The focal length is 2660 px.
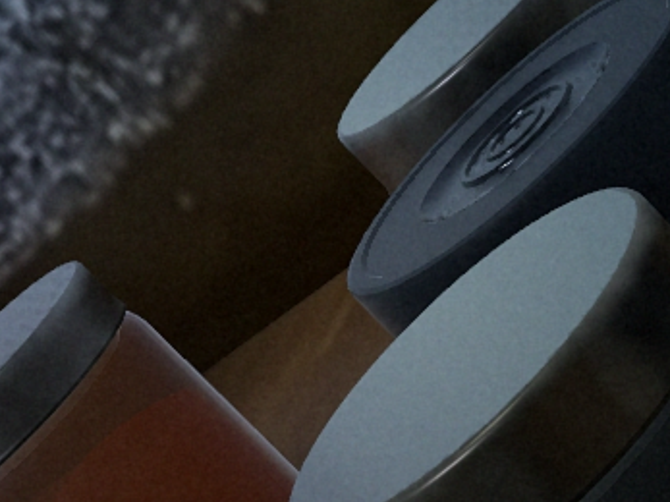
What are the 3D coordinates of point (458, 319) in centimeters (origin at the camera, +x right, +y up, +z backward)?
(1.9, -1.0, -40.5)

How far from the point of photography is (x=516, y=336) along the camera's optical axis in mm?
377

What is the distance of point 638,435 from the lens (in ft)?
1.18

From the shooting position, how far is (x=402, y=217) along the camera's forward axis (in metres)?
0.48

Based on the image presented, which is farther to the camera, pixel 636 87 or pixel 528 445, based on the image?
pixel 636 87

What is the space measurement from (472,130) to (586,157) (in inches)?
2.57

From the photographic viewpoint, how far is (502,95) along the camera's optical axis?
49.0 cm

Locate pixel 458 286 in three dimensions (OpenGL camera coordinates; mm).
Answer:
(19, -6, -419)

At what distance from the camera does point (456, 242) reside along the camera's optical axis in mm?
432

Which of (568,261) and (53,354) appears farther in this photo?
(53,354)

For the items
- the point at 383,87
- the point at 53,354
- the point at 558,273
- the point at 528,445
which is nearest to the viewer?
the point at 528,445

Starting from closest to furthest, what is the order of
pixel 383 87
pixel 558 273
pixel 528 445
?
pixel 528 445, pixel 558 273, pixel 383 87

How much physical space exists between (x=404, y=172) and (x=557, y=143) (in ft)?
0.33

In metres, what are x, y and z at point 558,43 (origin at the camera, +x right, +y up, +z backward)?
(0.041, 0.038, -0.488)

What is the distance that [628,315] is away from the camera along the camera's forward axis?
0.36m

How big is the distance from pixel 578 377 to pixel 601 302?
11mm

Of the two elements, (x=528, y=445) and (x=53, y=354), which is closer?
(x=528, y=445)

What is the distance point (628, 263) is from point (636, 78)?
69 mm

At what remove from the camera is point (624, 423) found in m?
0.36

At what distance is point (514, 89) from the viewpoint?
48.6cm

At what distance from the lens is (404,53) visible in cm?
56.2

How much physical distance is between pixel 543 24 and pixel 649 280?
154 mm
